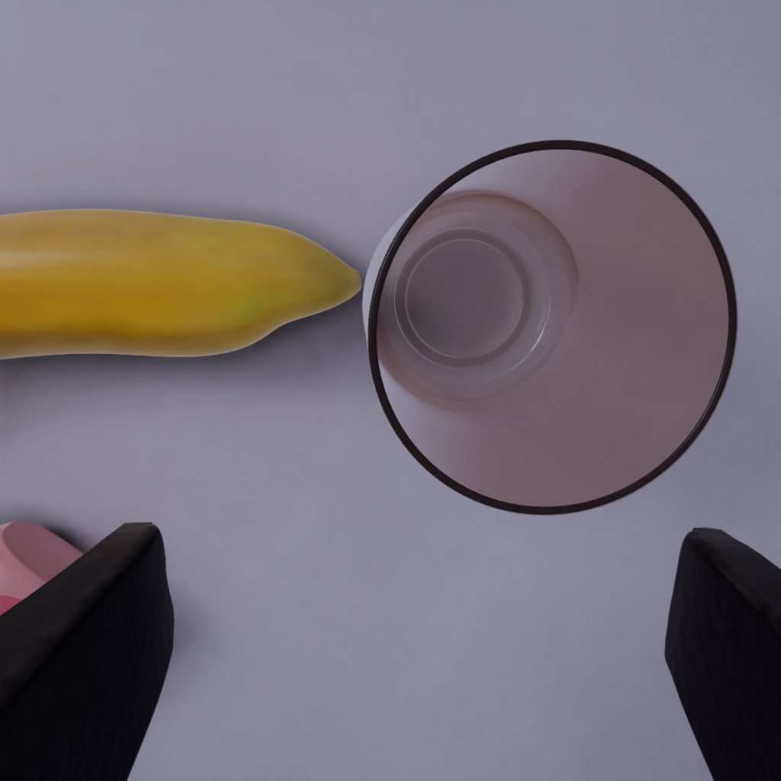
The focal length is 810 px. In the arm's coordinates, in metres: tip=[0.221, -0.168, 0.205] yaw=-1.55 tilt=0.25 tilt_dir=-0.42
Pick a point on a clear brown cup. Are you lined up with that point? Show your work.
Clear brown cup: pixel (511, 329)
Spot straight below the gripper: (370, 405)
Error right in the picture ≈ 0.043 m
Error up in the picture ≈ 0.023 m
Picture right, in the arm's axes = (cos(yaw), sin(yaw)) = (cos(-1.55), sin(-1.55)) = (0.021, -1.000)
Picture up, in the arm's axes = (-sin(yaw), cos(yaw)) = (1.000, 0.021)
Move = error right × picture right + error up × picture up = 0.043 × (0.021, -1.000) + 0.023 × (1.000, 0.021) = (0.024, -0.043) m
Target = tip + move = (0.221, -0.168) + (0.024, -0.043) = (0.245, -0.211) m
Length of the move = √(0.024² + (-0.043)²) = 0.049 m
Lined up (within 0.02 m)? 0.049 ≥ 0.02, so no
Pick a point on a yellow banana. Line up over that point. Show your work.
Yellow banana: pixel (95, 307)
Spot straight below the gripper: (370, 405)
Error right in the picture ≈ -0.069 m
Error up in the picture ≈ 0.033 m
Picture right, in the arm's axes = (cos(yaw), sin(yaw)) = (cos(-1.55), sin(-1.55)) = (0.021, -1.000)
Picture up, in the arm's axes = (-sin(yaw), cos(yaw)) = (1.000, 0.021)
Move = error right × picture right + error up × picture up = -0.069 × (0.021, -1.000) + 0.033 × (1.000, 0.021) = (0.032, 0.070) m
Target = tip + move = (0.221, -0.168) + (0.032, 0.070) = (0.253, -0.098) m
Length of the move = √(0.032² + 0.070²) = 0.077 m
Lined up before the move (within 0.02 m)? 0.077 ≥ 0.02, so no
